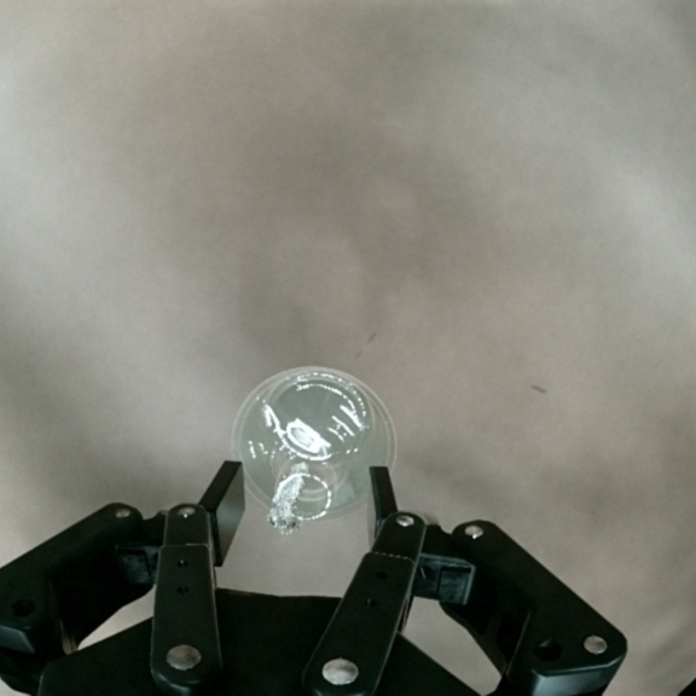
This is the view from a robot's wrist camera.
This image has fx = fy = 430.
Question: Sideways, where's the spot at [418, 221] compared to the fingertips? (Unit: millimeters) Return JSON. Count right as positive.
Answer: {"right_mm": 55}

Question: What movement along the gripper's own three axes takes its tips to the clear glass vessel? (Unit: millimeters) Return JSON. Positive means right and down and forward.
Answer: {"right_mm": -6, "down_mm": -12, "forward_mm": 22}

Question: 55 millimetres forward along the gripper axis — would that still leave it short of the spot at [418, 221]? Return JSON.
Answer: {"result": true}

